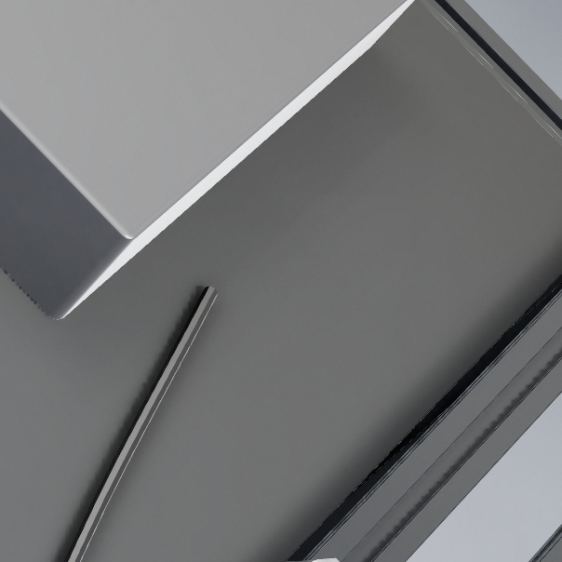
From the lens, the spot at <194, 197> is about 5 feet away.
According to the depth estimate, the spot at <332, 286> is 5 feet from the camera.
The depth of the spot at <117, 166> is 5 feet.
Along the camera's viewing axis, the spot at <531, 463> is 8 feet out.
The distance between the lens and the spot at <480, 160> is 5 feet.
